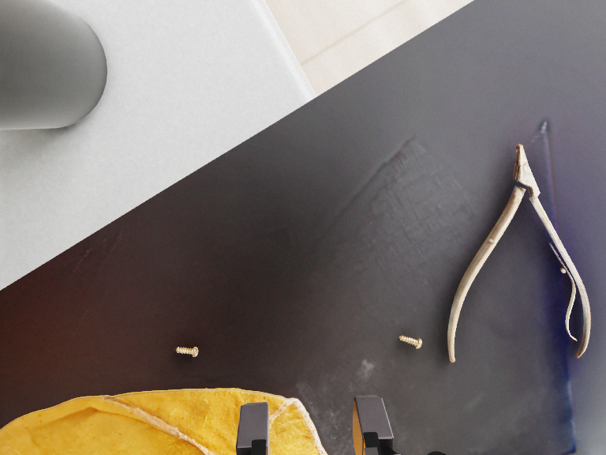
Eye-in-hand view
Measured only along the gripper's pointing direction, how far away from the fingertips is the metal nippers at (497, 235)? -> 5.8 centimetres.
Measured only along the gripper's pointing direction, how far away from the fingertips is the surface at (43, 116)? -> 39.1 centimetres.
Measured only along the gripper's pointing direction, how far away from the fingertips is the surface at (188, 396)? -> 4.9 centimetres.
Measured only along the gripper's pointing direction, how far away from the fingertips is the surface at (16, 43)? -> 29.9 centimetres.
Sideways adjustment for the metal nippers at (497, 235)? -> 7.5 centimetres right.
